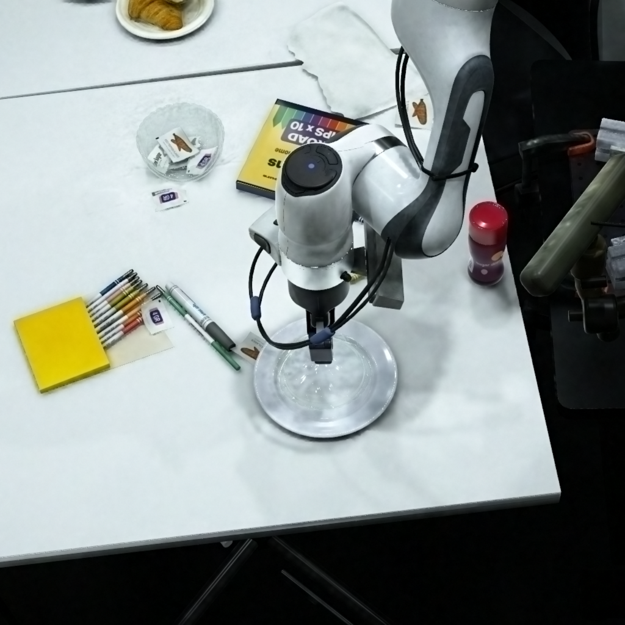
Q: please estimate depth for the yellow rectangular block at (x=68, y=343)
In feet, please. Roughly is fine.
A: 8 feet
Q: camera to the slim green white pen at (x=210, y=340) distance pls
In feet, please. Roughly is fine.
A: 8 feet
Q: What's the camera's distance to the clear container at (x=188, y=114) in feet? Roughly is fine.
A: 9 feet
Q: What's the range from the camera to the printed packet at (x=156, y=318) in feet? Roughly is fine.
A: 8 feet
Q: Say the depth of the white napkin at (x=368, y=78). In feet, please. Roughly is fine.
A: 9 feet
